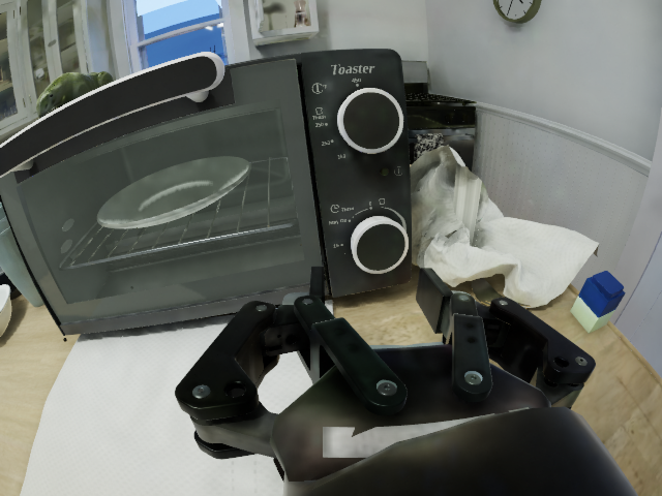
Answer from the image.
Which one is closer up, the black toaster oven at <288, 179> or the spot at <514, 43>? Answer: black toaster oven at <288, 179>
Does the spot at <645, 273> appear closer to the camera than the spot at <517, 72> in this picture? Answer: yes
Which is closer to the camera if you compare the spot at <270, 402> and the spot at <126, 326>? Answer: spot at <270, 402>
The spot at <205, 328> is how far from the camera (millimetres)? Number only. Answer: 239
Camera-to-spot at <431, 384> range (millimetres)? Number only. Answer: 75
